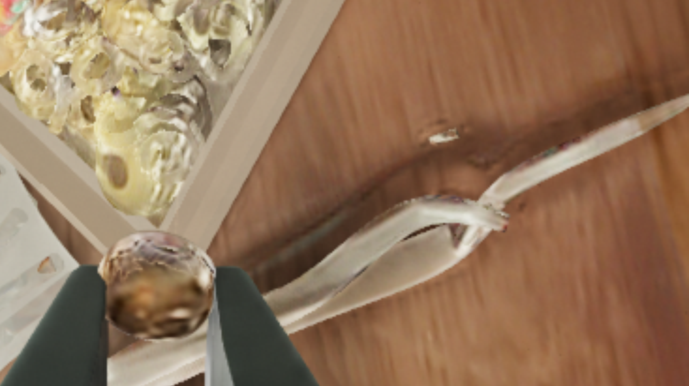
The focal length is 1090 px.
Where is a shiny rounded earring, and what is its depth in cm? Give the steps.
Location: (166, 274)
Opposite edges: (156, 230), (156, 342)
Size in pixels = 342 - 230 = 112 px
Actual size ≈ 1.1 cm
Depth = focal length * actual size / size in pixels = 1090 * 1.1 / 112 = 10.7 cm
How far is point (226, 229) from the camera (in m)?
0.206
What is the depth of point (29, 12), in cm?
21.7
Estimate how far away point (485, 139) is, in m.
0.180
